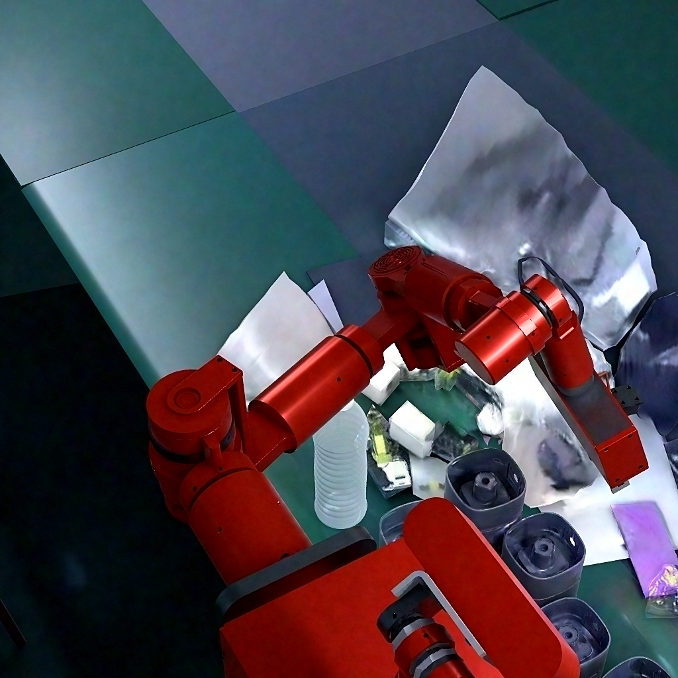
### Is the gap between the camera and the spot at pixel (12, 41) smaller than 2 metres?
Nope

### Estimate depth: the translucent water bottle located at (336, 495).
About 1.70 metres

### How far does the translucent water bottle located at (336, 495) sit from the dark grey plastic housing located at (547, 539)?
About 0.26 metres

